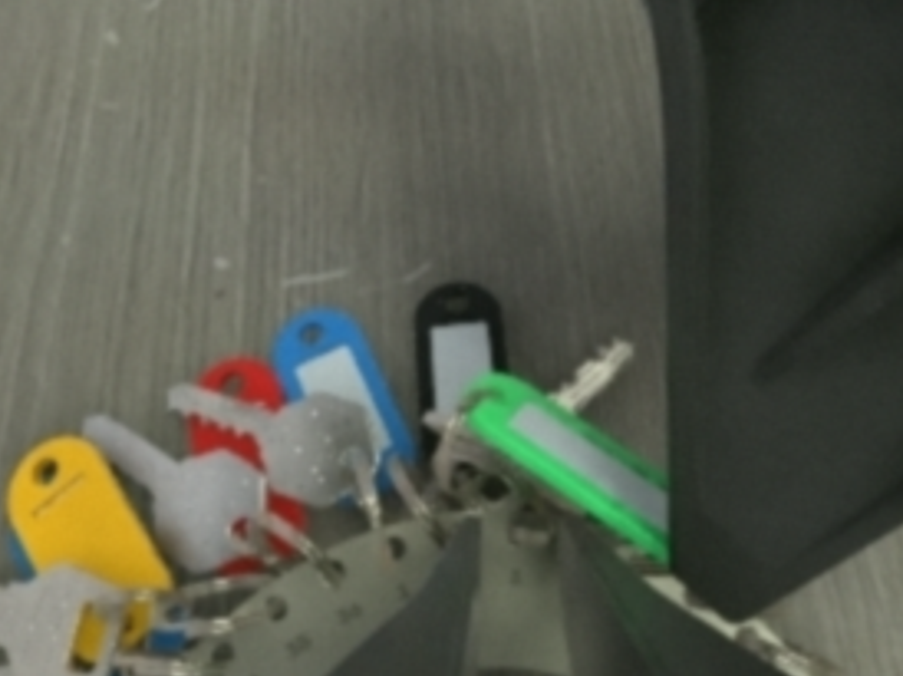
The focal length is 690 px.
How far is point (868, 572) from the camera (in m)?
0.15
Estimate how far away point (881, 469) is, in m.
0.08
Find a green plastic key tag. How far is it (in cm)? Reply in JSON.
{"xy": [542, 430], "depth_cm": 11.1}
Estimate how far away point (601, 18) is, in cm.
21.6
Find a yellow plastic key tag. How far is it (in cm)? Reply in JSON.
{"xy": [120, 542], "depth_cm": 14.1}
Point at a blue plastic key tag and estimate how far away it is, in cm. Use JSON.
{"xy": [350, 367], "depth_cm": 16.6}
